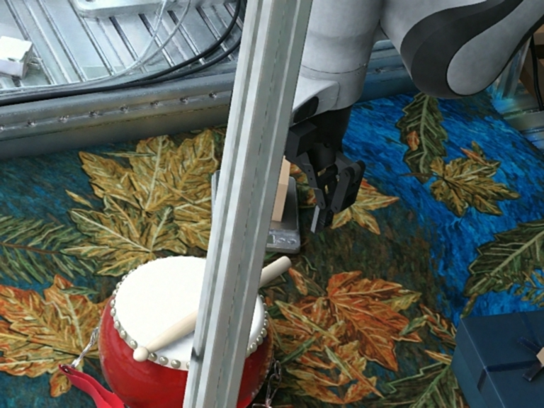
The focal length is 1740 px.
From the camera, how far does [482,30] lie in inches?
62.26

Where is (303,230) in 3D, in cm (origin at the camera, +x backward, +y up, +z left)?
(-210.8, -3.2, -3.8)

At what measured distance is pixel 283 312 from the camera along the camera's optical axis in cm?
199.7

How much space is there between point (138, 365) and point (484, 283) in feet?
1.641

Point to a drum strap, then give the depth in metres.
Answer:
(77, 380), 1.849 metres

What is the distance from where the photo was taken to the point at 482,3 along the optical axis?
62.49 inches

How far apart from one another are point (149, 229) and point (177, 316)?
28.2cm

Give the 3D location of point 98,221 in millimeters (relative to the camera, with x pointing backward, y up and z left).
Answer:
(-2068, -21, 206)

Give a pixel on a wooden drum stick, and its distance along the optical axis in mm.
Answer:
(182,325), 1775 mm

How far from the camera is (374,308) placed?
2.024m

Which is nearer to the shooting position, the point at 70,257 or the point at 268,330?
the point at 268,330

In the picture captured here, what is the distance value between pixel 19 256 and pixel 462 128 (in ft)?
2.092

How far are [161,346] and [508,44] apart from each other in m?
0.466

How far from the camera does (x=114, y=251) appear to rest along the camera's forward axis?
2.033 m

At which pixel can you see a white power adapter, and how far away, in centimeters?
(15, 55), 212.0 centimeters

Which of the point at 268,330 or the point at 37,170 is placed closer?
the point at 268,330

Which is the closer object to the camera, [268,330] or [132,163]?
[268,330]

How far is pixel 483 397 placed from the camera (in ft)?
6.170

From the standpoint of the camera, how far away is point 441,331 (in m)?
2.011

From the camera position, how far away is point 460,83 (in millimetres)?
1600
